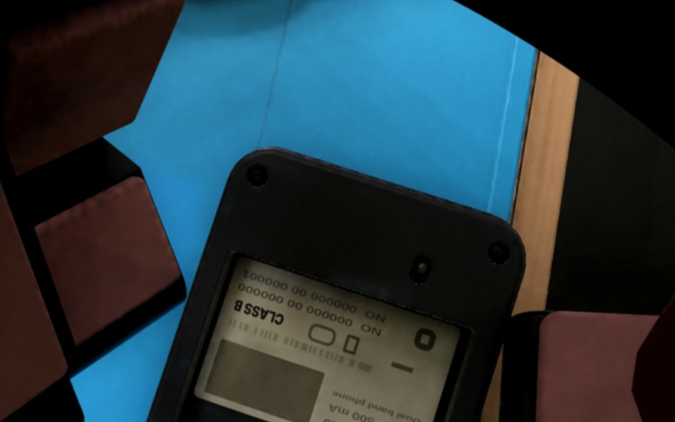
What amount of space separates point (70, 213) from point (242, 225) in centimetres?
2.7

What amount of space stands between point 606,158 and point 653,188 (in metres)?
0.038

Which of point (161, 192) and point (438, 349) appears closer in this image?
point (438, 349)

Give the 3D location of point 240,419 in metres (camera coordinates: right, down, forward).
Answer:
(-0.016, 0.034, 0.126)

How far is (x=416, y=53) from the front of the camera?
0.583 feet

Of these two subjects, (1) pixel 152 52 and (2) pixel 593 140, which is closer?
(1) pixel 152 52

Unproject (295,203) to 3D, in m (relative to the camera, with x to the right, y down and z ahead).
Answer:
(-0.007, -0.001, 0.123)

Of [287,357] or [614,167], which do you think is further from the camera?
[614,167]

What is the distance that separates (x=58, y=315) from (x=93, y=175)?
0.044 metres

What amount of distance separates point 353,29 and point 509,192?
53 mm

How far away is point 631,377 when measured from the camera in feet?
0.339

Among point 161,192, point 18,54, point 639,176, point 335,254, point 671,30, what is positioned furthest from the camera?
point 639,176

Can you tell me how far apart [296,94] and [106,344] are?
0.260 feet

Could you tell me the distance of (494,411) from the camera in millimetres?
167

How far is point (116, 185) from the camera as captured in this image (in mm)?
117

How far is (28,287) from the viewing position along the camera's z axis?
0.071 meters

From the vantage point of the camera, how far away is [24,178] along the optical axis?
0.375 feet

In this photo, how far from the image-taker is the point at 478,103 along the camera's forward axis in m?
0.176

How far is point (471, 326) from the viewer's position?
12.0 cm

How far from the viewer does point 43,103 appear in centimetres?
8.8

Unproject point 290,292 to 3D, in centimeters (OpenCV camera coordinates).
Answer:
(-0.8, 1.4, 12.7)

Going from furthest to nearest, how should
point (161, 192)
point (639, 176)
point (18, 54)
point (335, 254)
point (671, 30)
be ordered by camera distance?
point (639, 176), point (161, 192), point (335, 254), point (18, 54), point (671, 30)

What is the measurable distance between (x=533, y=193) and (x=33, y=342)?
0.126m
